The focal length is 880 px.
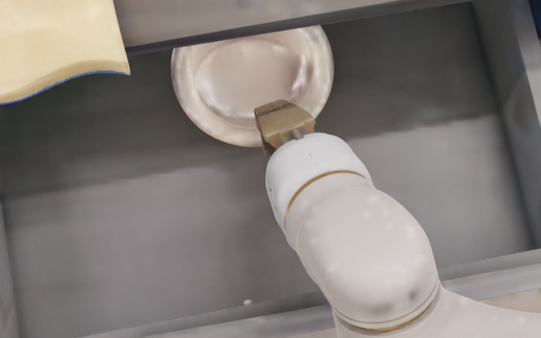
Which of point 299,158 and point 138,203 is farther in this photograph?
point 138,203

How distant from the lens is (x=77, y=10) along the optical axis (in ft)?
1.960

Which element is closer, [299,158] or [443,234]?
[299,158]

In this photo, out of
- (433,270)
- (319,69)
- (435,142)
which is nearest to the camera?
(433,270)

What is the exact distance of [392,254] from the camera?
557mm

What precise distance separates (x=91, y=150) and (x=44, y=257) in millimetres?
111

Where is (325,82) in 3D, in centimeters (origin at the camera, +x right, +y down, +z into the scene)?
(5.1, -8.1, 81.5)

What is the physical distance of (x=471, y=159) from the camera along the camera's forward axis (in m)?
0.871

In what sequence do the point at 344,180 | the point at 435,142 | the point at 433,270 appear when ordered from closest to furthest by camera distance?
the point at 433,270
the point at 344,180
the point at 435,142

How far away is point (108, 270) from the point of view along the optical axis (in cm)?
82.8

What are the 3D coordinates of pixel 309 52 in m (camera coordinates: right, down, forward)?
(0.037, -0.110, 0.830)

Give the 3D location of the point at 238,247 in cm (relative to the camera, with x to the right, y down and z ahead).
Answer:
(-3.1, 7.5, 84.0)

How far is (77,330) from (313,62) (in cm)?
33.2

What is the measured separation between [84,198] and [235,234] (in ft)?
0.489

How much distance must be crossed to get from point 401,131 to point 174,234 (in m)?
0.246

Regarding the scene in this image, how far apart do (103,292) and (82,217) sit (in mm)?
74

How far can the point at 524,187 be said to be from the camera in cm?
85.4

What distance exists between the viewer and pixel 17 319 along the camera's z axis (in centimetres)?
80.8

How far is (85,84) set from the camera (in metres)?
0.864

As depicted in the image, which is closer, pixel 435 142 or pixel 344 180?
pixel 344 180

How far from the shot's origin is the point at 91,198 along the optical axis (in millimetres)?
841

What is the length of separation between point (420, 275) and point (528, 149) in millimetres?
316

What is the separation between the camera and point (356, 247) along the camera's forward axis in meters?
0.570
